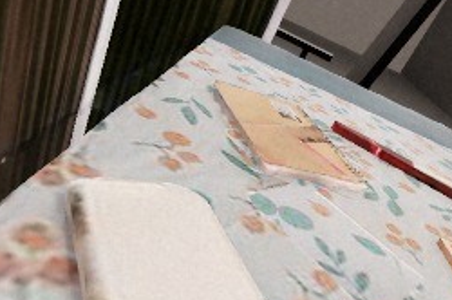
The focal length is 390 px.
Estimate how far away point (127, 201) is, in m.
0.254
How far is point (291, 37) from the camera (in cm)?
159.1
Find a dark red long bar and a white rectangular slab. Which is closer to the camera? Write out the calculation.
Dark red long bar: at (434, 183), depth ≈ 58.5 cm
White rectangular slab: at (178, 286), depth ≈ 21.2 cm
Compare the depths: 21.2 < 58.5
Closer: white rectangular slab
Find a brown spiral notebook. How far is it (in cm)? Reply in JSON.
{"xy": [279, 125], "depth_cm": 51.3}
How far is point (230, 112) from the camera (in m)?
0.498
